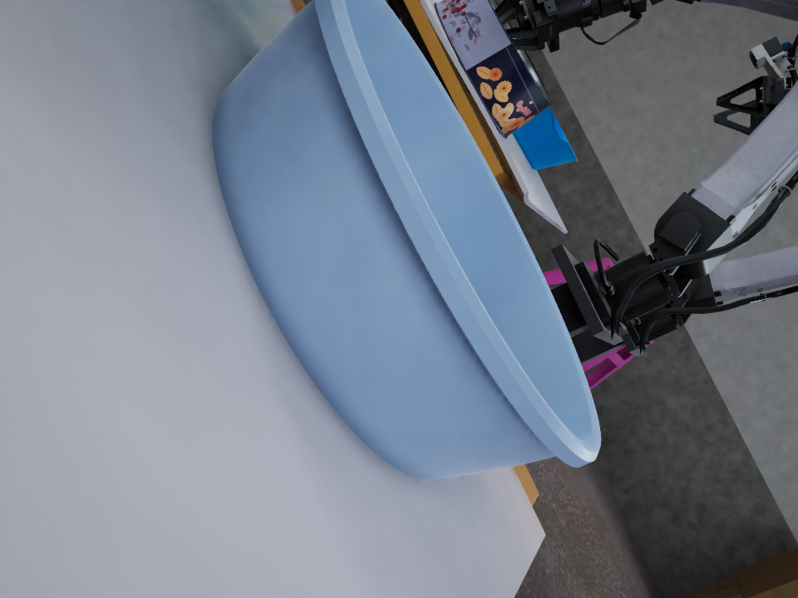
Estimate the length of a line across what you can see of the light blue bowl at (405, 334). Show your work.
Actual size ≈ 15.8 cm
Opposite edges: (277, 33), (495, 470)
Size in pixels = √((495 - 277)² + (470 - 33)²) = 488 px
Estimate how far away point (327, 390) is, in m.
0.249
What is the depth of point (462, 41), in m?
0.946
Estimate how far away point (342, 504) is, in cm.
22.8
